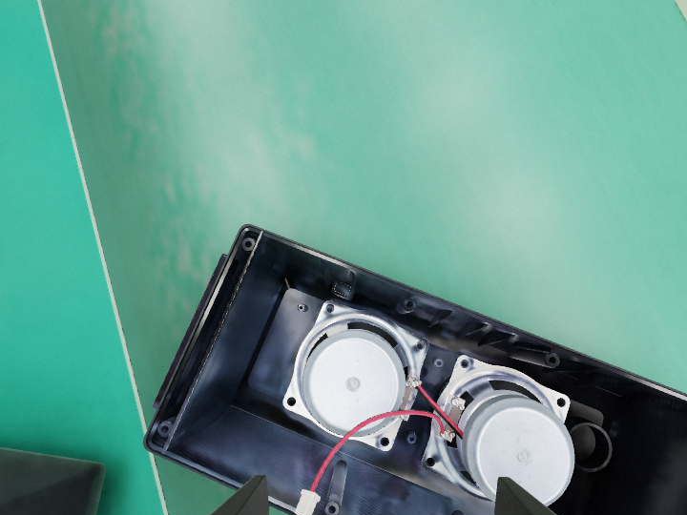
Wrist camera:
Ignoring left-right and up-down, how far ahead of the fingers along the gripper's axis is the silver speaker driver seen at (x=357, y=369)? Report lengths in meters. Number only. 0.059
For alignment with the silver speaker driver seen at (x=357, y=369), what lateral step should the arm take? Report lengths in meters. left: 0.009
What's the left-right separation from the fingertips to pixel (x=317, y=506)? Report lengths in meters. left: 0.024
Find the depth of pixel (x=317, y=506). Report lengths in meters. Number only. 0.135
